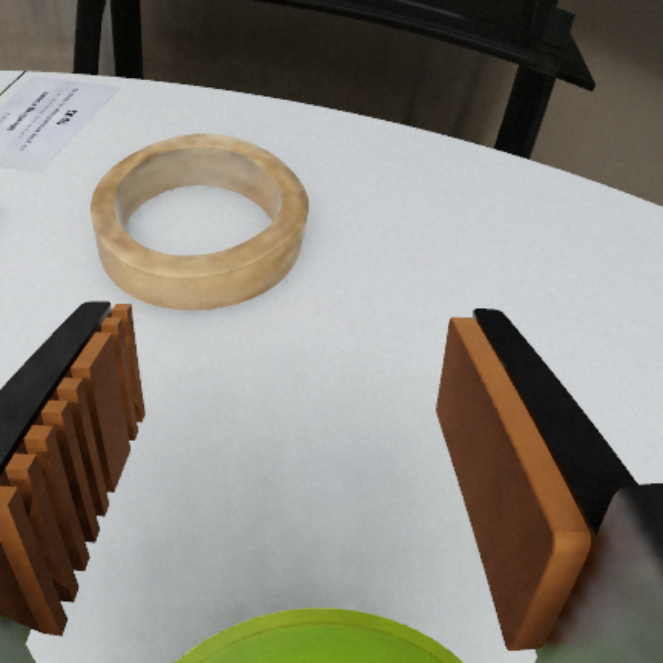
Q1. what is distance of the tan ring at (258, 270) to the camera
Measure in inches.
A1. ~9.7 inches.

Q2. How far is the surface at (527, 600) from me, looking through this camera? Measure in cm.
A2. ~4.1 centimetres.

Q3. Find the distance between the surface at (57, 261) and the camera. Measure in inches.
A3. ~10.1 inches.

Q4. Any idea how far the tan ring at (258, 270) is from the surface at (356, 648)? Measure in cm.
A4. ~16.9 centimetres.

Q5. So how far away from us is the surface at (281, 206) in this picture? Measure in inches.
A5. ~10.4 inches.

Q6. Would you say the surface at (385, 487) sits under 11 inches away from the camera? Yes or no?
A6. Yes.

